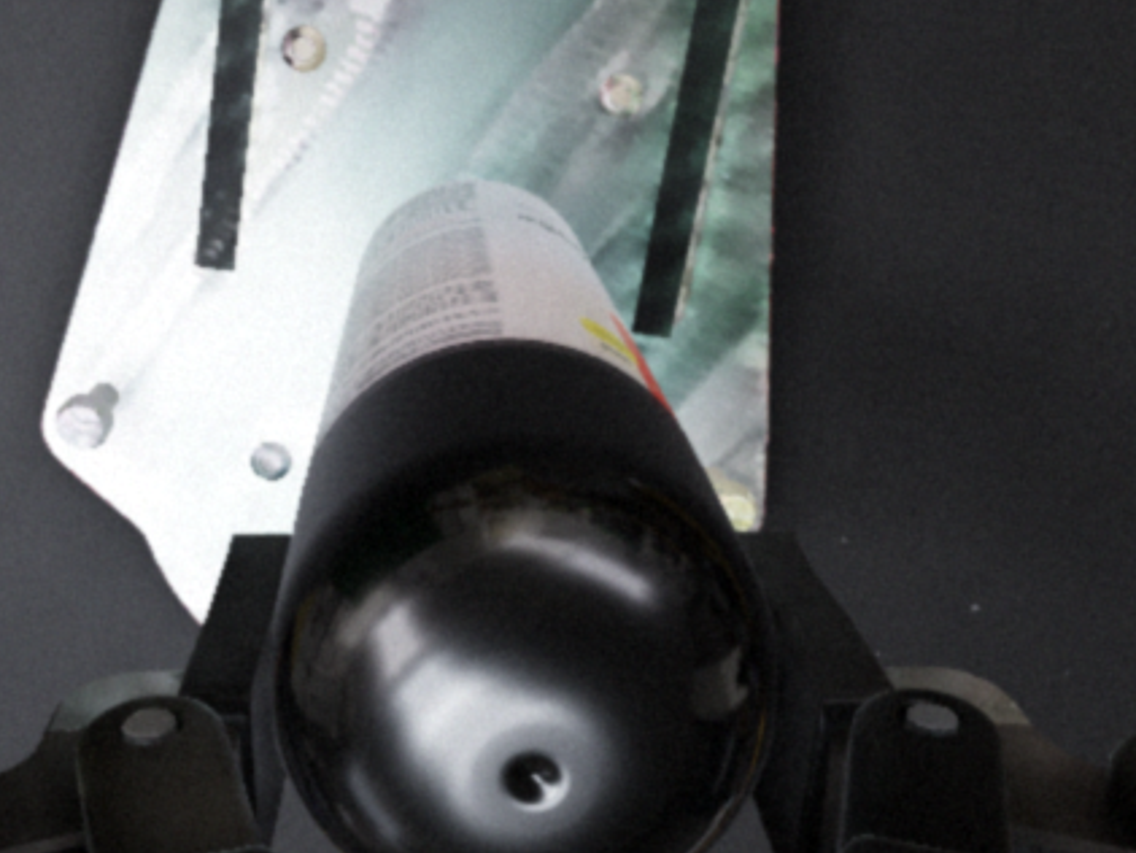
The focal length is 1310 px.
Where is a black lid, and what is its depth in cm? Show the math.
Location: (449, 735)
Edges: (272, 633), (773, 633)
Span in the image = 773 - 272 = 501 px
True span: about 4.7 cm
Depth = focal length * true span / span in the image = 1310 * 4.7 / 501 = 12.3 cm
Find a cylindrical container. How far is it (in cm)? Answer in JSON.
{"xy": [516, 255], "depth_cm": 20.9}
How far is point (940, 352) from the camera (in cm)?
35.6
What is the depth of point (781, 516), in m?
0.37
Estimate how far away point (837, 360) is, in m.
0.36
